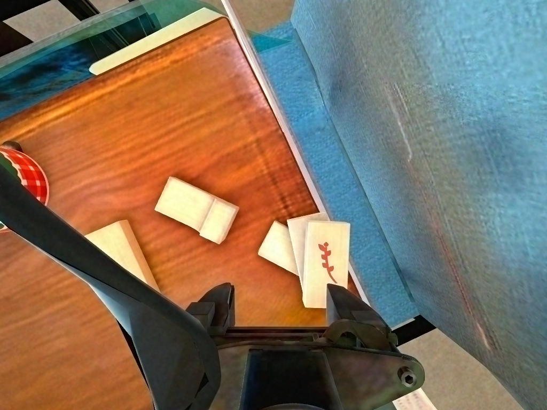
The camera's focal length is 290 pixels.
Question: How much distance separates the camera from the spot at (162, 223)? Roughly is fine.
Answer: around 10 inches

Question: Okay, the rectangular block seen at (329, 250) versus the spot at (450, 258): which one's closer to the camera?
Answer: the rectangular block seen at (329, 250)

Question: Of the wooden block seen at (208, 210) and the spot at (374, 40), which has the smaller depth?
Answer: the wooden block seen at (208, 210)

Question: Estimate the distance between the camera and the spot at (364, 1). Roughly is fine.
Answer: around 12 inches

